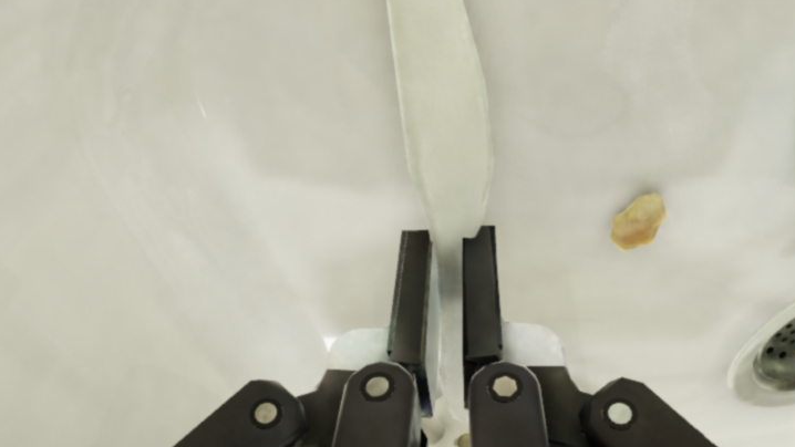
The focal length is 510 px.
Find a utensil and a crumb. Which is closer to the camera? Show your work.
Utensil: at (444, 51), depth ≈ 8.3 cm
Crumb: at (647, 211), depth ≈ 13.8 cm
Comparison: 8.3 < 13.8
Answer: utensil
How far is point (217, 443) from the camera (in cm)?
6.9
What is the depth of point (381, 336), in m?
0.094
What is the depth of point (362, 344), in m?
0.092
